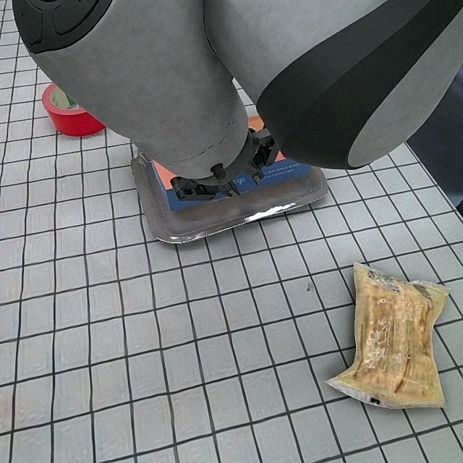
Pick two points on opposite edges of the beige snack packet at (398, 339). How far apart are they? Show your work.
Physical size ~ 14.8 cm
Endpoints: (382, 407), (413, 280)
Apparent size = sqrt((413 - 382)**2 + (407 - 280)**2) = 131 px
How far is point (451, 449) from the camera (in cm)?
36.5
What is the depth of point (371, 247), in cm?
49.2
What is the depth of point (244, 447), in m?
0.36
